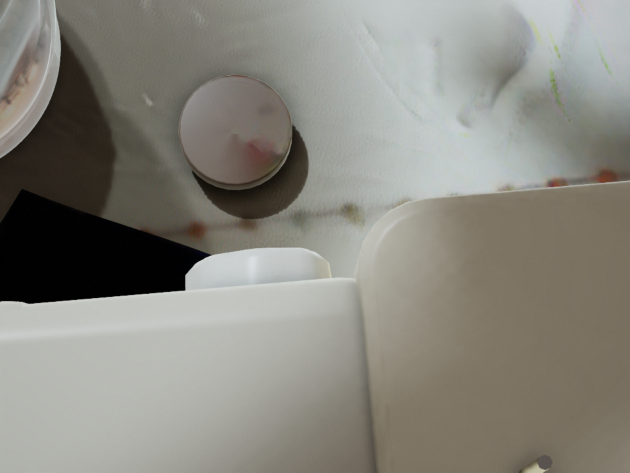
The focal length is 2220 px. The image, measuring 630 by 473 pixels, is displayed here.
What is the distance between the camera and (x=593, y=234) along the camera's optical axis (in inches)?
24.85

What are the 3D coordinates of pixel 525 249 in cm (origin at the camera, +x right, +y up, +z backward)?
(6.0, -0.4, -63.0)

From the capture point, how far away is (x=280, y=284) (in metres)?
0.64

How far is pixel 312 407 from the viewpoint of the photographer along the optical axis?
62.4cm

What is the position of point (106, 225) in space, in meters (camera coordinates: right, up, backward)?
(-0.080, 0.004, -0.856)

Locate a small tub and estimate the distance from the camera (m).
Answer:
(227, 147), 0.916 m

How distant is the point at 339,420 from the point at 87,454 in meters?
0.07

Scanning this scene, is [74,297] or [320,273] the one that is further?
[74,297]

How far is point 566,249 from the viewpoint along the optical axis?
0.63 metres

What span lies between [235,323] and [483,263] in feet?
0.24

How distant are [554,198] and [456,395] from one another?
0.06 metres

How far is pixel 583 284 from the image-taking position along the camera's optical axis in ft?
2.06

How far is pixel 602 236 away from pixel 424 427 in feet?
0.24

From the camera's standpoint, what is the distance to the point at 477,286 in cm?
62.8

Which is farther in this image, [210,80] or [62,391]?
[210,80]

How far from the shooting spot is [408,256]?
0.63m

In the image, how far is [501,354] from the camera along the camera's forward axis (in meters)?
0.62

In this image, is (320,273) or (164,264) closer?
(320,273)
